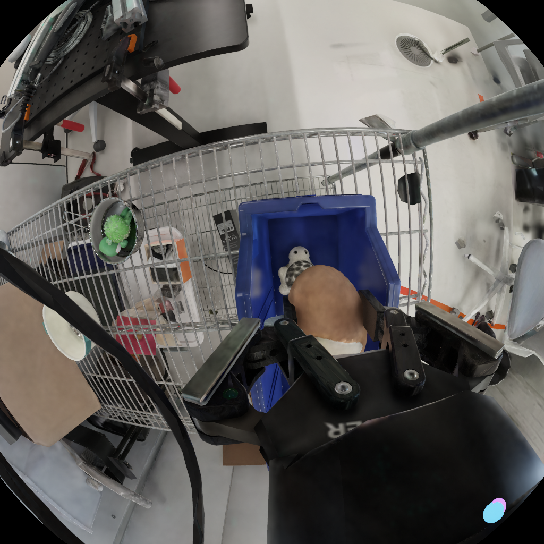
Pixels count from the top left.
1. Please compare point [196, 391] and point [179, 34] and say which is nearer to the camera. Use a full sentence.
Depth-wise, of point [196, 391] and point [179, 34], the nearer is point [196, 391].
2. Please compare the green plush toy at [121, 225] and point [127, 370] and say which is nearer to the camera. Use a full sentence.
Depth-wise, of the green plush toy at [121, 225] and point [127, 370], the nearer is point [127, 370].
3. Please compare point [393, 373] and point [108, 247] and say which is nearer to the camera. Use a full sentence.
Depth-wise, of point [393, 373] and point [108, 247], the nearer is point [393, 373].
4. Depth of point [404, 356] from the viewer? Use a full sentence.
Judging by eye, point [404, 356] is 77 mm from the camera.
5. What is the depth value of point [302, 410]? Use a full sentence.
The camera is separated from point [302, 410] by 68 mm.
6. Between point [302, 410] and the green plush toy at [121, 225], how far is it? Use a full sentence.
As the crow flies, the green plush toy at [121, 225] to point [302, 410] is 324 mm.
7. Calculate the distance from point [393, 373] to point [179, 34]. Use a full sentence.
The segment joining point [393, 373] and point [179, 34] has a length of 427 mm.
